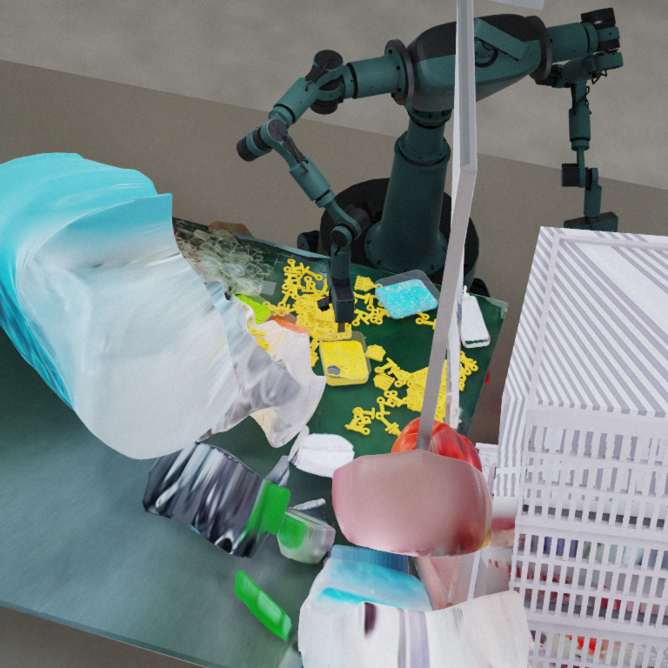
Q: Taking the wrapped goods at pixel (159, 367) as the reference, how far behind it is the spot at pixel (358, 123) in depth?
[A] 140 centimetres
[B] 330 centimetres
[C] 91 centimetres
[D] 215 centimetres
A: D
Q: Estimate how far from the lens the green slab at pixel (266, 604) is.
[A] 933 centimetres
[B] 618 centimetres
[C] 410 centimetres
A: C
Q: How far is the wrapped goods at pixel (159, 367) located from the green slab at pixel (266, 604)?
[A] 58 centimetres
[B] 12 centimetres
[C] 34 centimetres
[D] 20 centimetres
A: A
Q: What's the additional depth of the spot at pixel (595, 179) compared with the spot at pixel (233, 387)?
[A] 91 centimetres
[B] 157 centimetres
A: A
